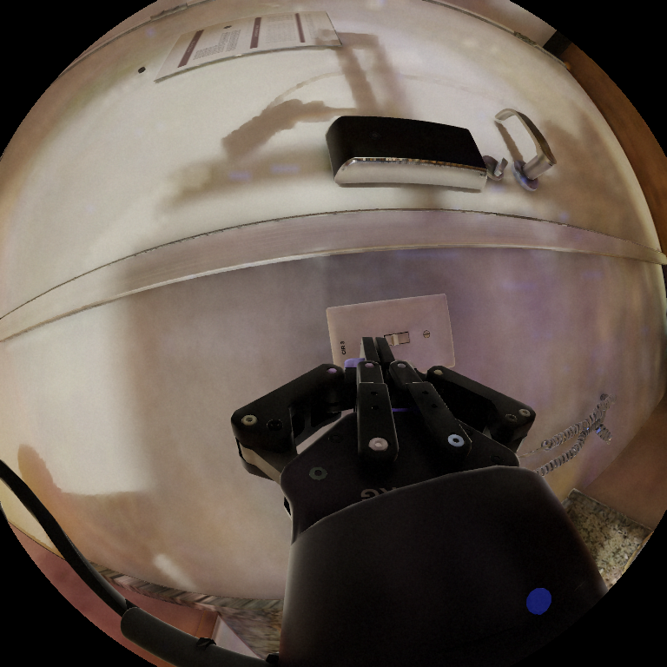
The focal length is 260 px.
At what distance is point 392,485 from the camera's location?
0.210 feet

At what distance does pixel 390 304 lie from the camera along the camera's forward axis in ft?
0.737

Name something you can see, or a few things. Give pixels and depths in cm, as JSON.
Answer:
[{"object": "telephone cord", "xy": [595, 418], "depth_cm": 22.3}]

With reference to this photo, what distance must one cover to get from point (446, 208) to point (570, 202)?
0.949 feet

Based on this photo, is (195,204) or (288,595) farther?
(195,204)

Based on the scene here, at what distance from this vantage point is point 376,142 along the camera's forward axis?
202mm

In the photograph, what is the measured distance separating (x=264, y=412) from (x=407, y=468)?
53mm

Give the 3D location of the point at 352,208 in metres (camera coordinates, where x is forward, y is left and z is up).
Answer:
(0.234, -0.018, 0.123)

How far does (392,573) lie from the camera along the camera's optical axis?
2.6cm

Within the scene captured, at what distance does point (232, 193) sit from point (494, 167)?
32.3 cm

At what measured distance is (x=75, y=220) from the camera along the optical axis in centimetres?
20.4

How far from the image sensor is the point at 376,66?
0.803ft

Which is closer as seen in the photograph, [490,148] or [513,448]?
[513,448]

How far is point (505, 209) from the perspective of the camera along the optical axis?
0.823 ft

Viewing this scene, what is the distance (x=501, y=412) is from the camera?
0.088 meters

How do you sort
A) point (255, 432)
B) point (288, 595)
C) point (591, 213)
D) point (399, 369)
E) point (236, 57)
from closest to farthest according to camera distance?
1. point (288, 595)
2. point (255, 432)
3. point (399, 369)
4. point (236, 57)
5. point (591, 213)

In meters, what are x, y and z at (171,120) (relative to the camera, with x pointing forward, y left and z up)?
(0.218, 0.220, 0.290)

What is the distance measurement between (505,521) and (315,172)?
0.287 m
